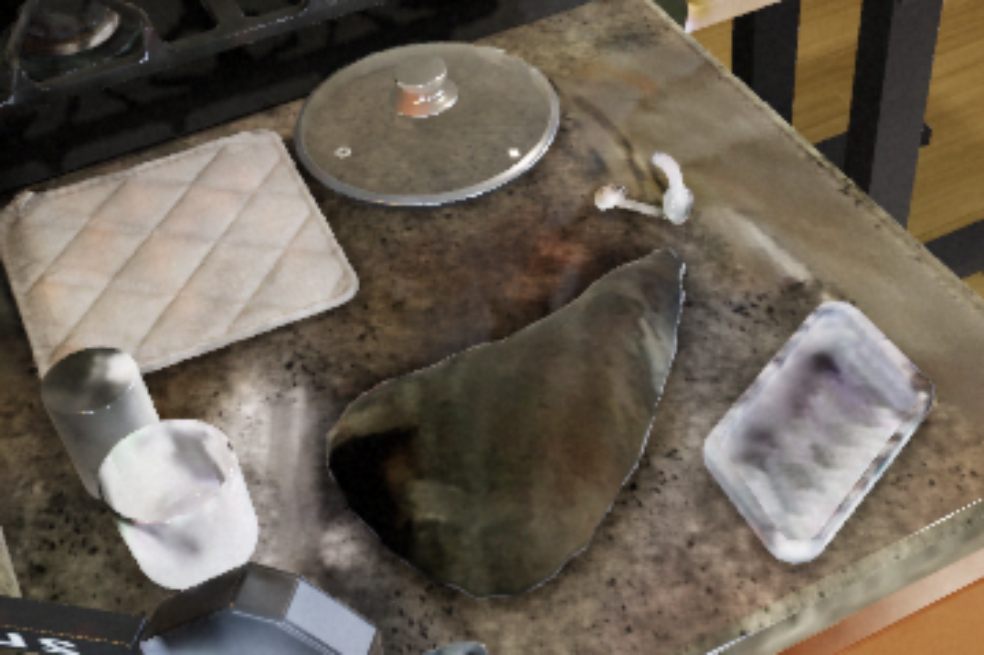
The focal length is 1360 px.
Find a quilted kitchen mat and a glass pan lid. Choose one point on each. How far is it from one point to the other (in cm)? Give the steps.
Quilted kitchen mat: pixel (234, 278), depth ~ 89.0 cm
Glass pan lid: pixel (404, 102), depth ~ 96.9 cm
Gap across the image ~ 16.6 cm
Depth gap = 96.9 - 89.0 = 7.9 cm
Straight-line distance = sqrt(gap across the image**2 + depth gap**2) = sqrt(16.6**2 + 7.9**2) = 18.4 cm
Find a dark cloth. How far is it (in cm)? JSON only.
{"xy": [552, 423], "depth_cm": 76.5}
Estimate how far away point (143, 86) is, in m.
1.057
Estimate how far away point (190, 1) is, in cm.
114.1
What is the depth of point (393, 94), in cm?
97.8
